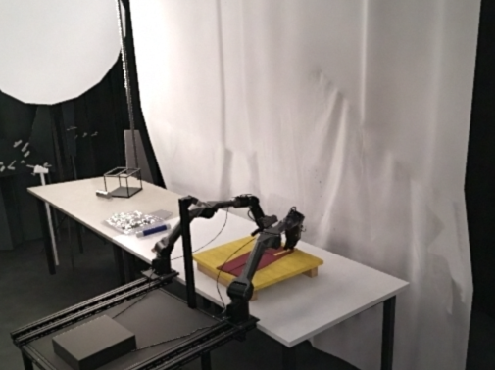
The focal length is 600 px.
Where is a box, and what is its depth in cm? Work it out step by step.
Pixel: (107, 340)
Opposite edges: (61, 359), (129, 330)
Size in pixels = √((129 − 61)² + (359 − 330)²) = 74 px
Real size ≈ 29.0 cm
Depth = focal length × real size ÷ size in pixels = 600 × 29.0 ÷ 74 = 235.1 cm
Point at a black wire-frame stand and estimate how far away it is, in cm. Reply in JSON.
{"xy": [122, 194], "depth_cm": 426.3}
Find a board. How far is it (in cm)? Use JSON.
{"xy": [311, 261], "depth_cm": 281.4}
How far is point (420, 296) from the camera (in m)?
2.799
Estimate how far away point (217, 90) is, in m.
3.703
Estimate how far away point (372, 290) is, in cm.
267.8
